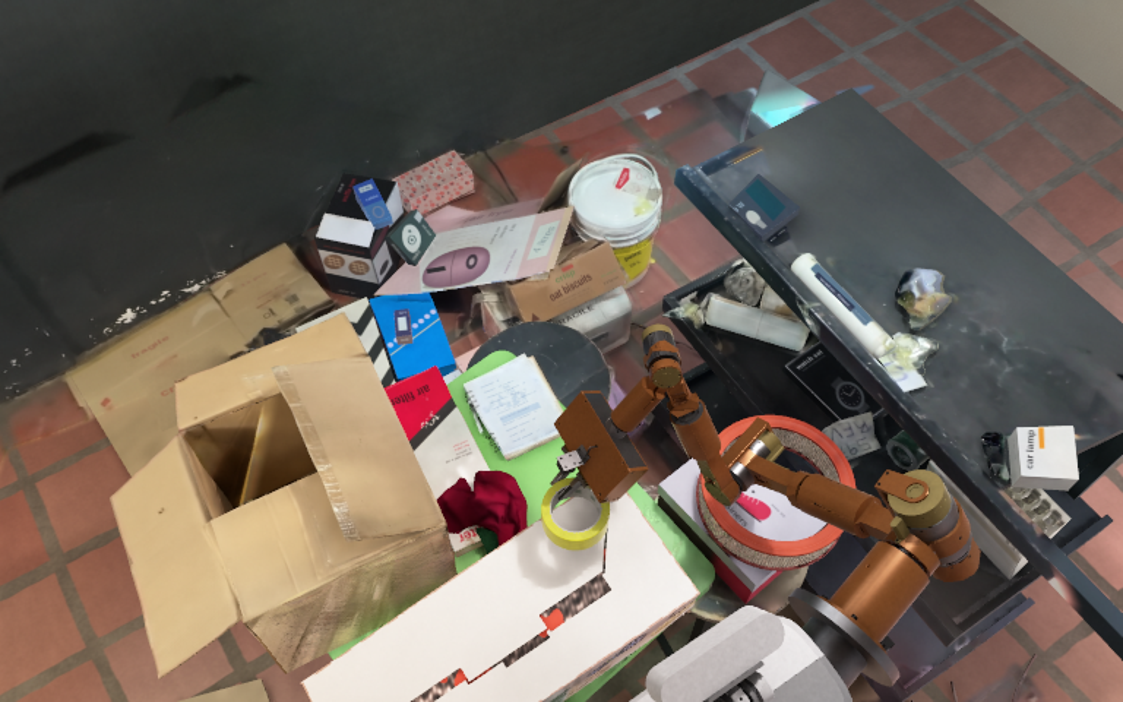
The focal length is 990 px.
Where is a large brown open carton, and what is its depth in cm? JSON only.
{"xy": [337, 546], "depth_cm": 161.3}
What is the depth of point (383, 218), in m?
2.93
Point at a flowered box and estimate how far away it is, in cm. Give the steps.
Pixel: (433, 179)
Edges: (425, 163), (444, 203)
Apparent span = √((444 − 425)² + (203 − 163)²) = 44 px
True span ≈ 14.7 cm
Depth = focal length × true span ÷ apparent span = 990 × 14.7 ÷ 44 = 330.8 cm
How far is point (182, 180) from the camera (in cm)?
282.3
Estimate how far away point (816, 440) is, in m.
1.88
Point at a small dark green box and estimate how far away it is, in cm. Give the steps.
Pixel: (404, 237)
Edges: (397, 253), (427, 223)
Apparent span = √((427 − 397)² + (253 − 223)²) = 42 px
True span ≈ 13.4 cm
Depth = focal length × true span ÷ apparent span = 990 × 13.4 ÷ 42 = 315.9 cm
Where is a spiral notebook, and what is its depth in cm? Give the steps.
Pixel: (500, 401)
Edges: (478, 427), (551, 390)
Apparent span = √((551 − 478)² + (427 − 390)²) = 82 px
True span ≈ 17.8 cm
Depth = focal length × true span ÷ apparent span = 990 × 17.8 ÷ 82 = 214.9 cm
